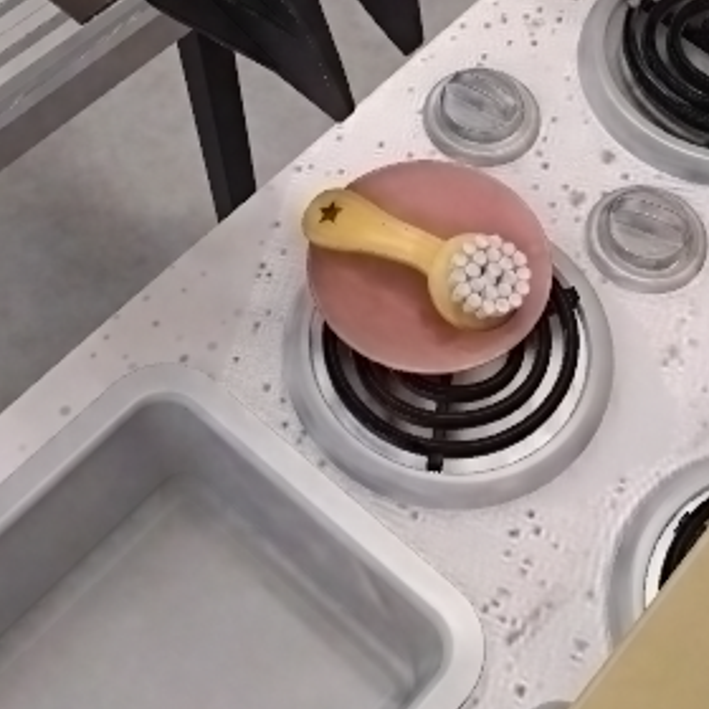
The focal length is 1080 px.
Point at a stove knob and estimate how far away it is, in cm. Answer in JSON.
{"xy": [487, 92], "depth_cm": 47.9}
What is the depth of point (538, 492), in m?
0.423
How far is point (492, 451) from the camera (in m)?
0.414
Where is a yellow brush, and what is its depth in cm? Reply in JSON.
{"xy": [487, 277], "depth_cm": 40.8}
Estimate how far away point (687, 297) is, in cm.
46.5
